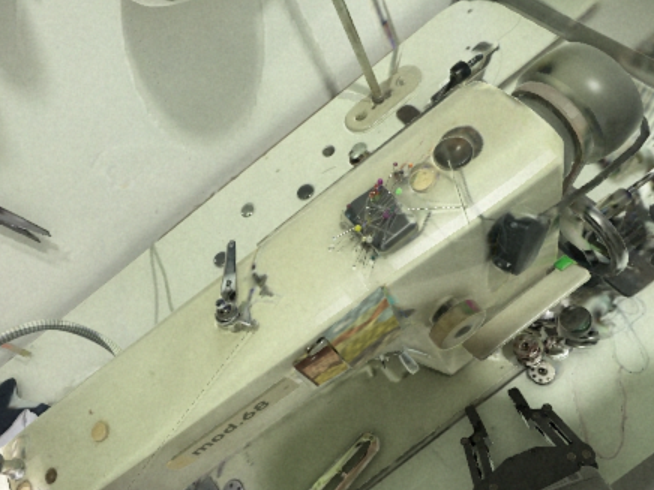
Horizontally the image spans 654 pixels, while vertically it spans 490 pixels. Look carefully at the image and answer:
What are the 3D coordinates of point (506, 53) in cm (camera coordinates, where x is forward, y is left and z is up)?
(67.5, -20.7, 22.4)

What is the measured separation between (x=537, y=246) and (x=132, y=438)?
0.949 feet

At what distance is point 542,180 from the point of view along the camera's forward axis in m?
0.354

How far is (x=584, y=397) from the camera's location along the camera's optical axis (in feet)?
1.582

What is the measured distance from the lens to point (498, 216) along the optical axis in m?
0.356

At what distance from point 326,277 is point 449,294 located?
0.328 feet

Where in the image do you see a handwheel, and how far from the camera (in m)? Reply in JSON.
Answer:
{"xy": [579, 62], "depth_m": 0.383}

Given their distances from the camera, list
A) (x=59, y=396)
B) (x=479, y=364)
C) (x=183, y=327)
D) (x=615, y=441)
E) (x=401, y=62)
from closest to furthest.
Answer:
(x=183, y=327) < (x=615, y=441) < (x=479, y=364) < (x=59, y=396) < (x=401, y=62)

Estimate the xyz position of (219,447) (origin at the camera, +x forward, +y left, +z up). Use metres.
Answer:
(0.384, 0.078, -0.146)

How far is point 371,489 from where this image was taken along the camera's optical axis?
0.495 meters

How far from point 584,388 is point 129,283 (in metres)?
0.522

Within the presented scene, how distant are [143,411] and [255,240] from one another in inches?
13.29

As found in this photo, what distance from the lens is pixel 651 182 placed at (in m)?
0.552

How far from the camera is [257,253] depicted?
14.94 inches

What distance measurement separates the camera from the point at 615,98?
1.238 feet

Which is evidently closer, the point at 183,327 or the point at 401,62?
the point at 183,327

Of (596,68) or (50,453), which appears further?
(596,68)

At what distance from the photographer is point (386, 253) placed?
344 millimetres
